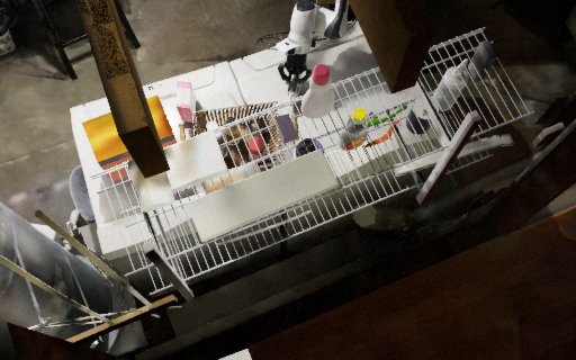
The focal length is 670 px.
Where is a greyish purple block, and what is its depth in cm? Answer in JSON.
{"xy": [289, 129], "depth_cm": 186.7}
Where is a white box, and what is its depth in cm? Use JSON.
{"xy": [203, 155], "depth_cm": 183.4}
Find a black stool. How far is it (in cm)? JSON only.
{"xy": [43, 12], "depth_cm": 324.6}
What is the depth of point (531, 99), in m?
3.69
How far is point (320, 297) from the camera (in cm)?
334.7
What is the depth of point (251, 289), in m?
3.32
